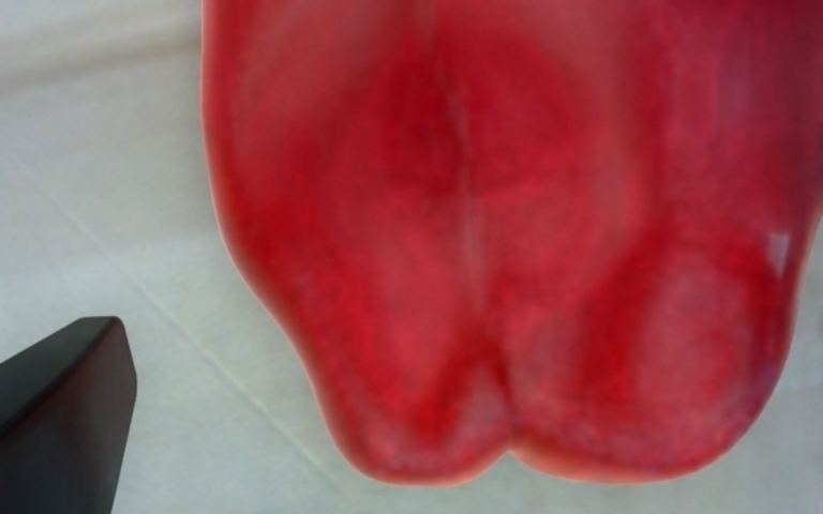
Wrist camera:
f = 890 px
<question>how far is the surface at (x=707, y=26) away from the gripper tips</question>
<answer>1.4 inches</answer>
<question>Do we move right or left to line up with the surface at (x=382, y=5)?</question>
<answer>left</answer>
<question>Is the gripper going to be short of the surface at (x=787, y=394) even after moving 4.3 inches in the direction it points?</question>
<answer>no</answer>
